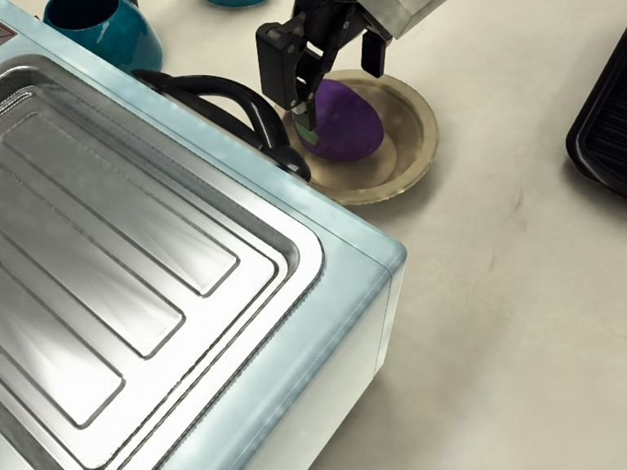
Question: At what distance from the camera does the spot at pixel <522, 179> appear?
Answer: 50 centimeters

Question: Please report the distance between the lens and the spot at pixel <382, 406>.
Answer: 40 centimeters

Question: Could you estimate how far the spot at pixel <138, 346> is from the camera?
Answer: 23 centimeters

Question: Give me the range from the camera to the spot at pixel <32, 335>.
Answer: 23 centimeters

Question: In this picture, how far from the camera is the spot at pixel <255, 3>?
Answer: 63 centimeters

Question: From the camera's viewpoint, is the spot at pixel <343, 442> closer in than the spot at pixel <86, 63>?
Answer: No

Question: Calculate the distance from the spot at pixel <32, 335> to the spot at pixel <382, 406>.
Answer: 26 centimeters

